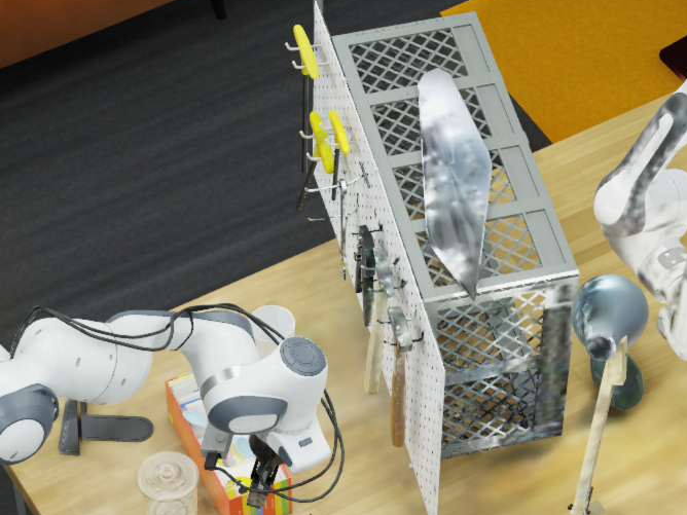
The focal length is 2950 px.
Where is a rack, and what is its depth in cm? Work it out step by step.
Location: (380, 188)
Opposite edges: (359, 31), (523, 442)
Apparent size = √((523 - 359)² + (442 - 31)²) = 443 px
Physical size ≈ 71.7 cm
Depth = focal length · physical size / apparent size = 2950 · 71.7 / 443 = 477.5 cm
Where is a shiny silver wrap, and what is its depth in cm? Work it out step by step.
Location: (462, 161)
Opposite edges: (423, 186), (490, 183)
Apparent size = √((490 - 423)² + (186 - 183)²) = 67 px
Physical size ≈ 10.4 cm
Depth = focal length · physical size / apparent size = 2950 · 10.4 / 67 = 457.9 cm
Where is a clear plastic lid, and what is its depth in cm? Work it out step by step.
Location: (165, 476)
Opposite edges: (135, 476), (199, 476)
Apparent size = 199 - 135 = 64 px
Physical size ≈ 9.9 cm
Depth = focal length · physical size / apparent size = 2950 · 9.9 / 64 = 456.3 cm
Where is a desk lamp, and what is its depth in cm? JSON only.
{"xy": [610, 306], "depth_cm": 431.6}
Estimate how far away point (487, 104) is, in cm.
469.8
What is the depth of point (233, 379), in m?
4.147
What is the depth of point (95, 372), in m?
3.956
